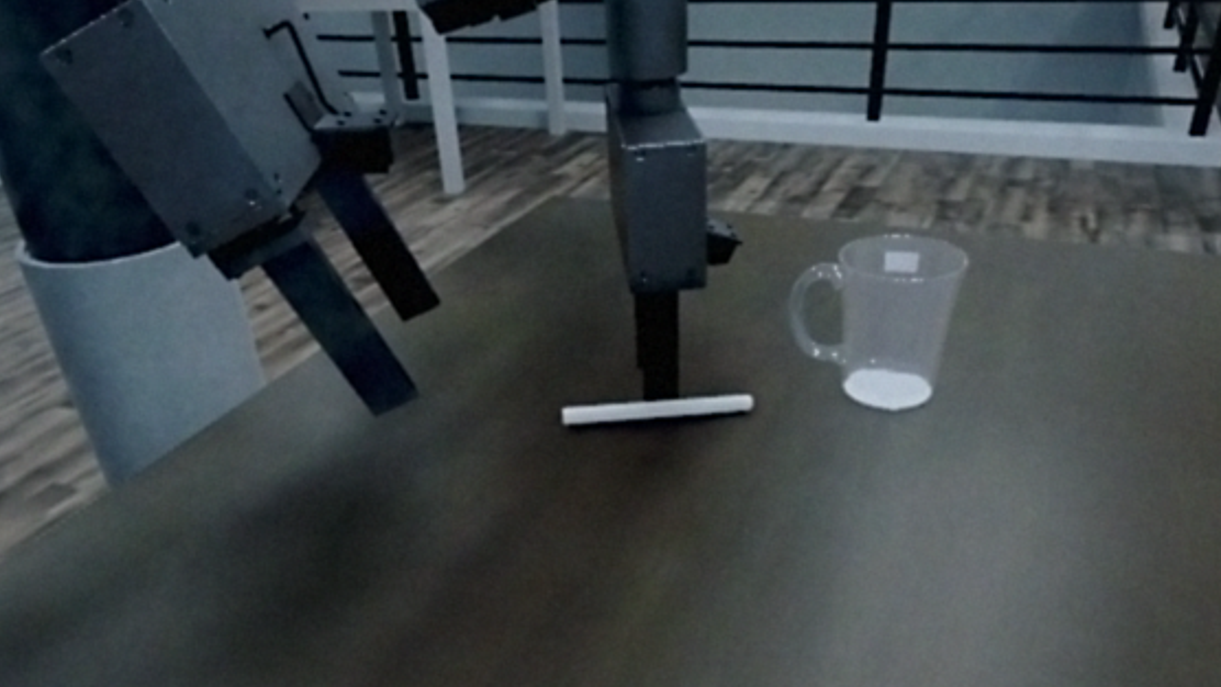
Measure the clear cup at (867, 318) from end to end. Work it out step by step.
Physical size ≈ 11.8 cm
Endpoints: (847, 394), (891, 234)
Size in pixels = √((891 - 847)² + (394 - 234)²) = 166 px
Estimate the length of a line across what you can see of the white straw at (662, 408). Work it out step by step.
Physical size ≈ 13.5 cm
Endpoints: (562, 416), (753, 402)
Size in pixels = √((753 - 562)² + (416 - 402)²) = 192 px
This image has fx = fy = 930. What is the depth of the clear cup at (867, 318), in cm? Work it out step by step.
Distance = focal length · physical size / size in pixels = 930 · 11.8 / 166 = 66.1 cm
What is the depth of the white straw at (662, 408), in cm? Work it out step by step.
Distance = focal length · physical size / size in pixels = 930 · 13.5 / 192 = 65.4 cm
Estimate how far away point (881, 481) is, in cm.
58.3
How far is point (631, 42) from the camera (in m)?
0.515
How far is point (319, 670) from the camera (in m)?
0.473
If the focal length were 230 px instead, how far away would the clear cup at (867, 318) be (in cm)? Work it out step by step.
Distance = focal length · physical size / size in pixels = 230 · 11.8 / 166 = 16.3 cm
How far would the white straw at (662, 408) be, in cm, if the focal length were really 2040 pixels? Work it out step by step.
Distance = focal length · physical size / size in pixels = 2040 · 13.5 / 192 = 143.4 cm
